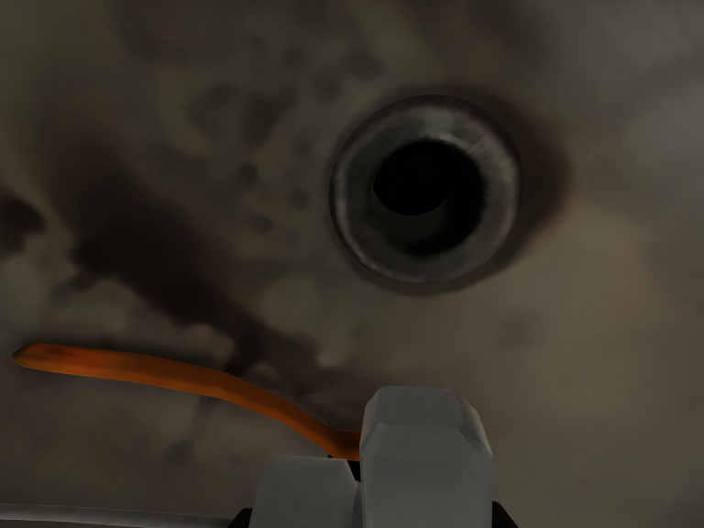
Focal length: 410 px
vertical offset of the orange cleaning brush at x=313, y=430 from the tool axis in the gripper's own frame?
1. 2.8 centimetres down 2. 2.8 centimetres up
1.
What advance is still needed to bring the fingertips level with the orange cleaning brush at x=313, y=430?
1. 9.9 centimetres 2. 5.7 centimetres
2.
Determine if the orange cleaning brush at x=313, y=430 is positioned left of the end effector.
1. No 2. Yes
2.
